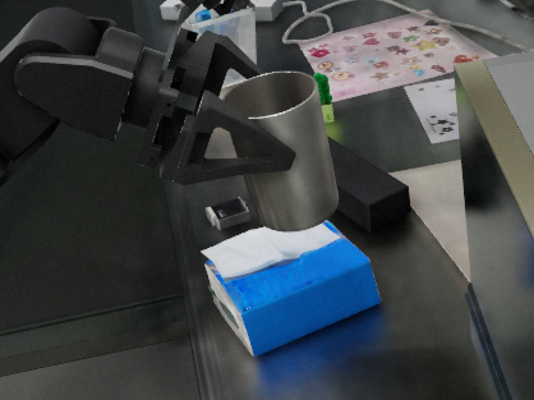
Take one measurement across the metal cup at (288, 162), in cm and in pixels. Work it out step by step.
Physical size ≈ 11.6 cm
Endpoints: (265, 74), (306, 229)
Size in the image = √((306 - 265)² + (229 - 74)²) = 160 px
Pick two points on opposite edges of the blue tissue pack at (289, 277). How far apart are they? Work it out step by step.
Physical size ≈ 14.5 cm
Endpoints: (218, 308), (357, 248)
Size in the image = √((357 - 218)² + (308 - 248)²) = 151 px
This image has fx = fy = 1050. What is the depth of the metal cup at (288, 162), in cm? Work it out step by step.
Depth = focal length × physical size / size in the image = 1050 × 11.6 / 160 = 76.1 cm
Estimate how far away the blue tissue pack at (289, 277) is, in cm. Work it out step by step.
Depth = focal length × physical size / size in the image = 1050 × 14.5 / 151 = 100.8 cm
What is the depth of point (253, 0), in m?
1.675
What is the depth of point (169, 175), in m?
0.721
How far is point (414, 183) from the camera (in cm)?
117.3
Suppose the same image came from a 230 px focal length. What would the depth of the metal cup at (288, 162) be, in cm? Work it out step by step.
Depth = focal length × physical size / size in the image = 230 × 11.6 / 160 = 16.7 cm
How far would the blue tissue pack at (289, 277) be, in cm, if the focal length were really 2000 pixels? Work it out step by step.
Depth = focal length × physical size / size in the image = 2000 × 14.5 / 151 = 192.1 cm
